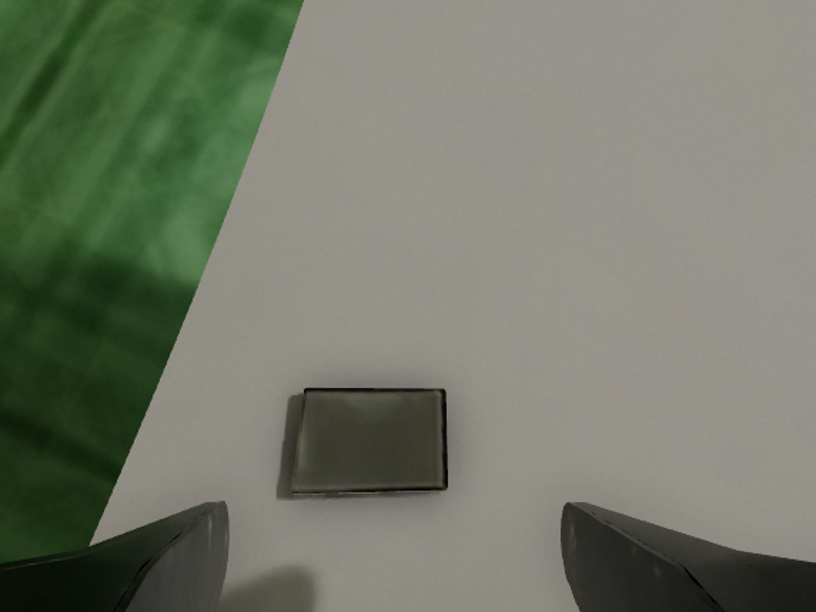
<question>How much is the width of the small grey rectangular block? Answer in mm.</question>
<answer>Approximately 16 mm</answer>
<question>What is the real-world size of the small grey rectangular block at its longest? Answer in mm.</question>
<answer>Approximately 22 mm</answer>
